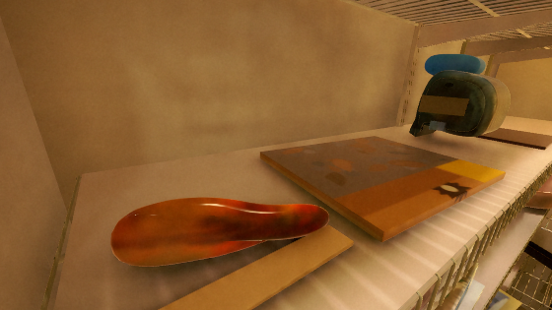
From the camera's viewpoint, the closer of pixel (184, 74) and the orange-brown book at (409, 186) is the orange-brown book at (409, 186).
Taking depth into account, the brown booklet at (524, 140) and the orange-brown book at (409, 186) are 19.5 inches apart.
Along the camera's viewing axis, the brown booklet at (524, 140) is 19.4 inches out.
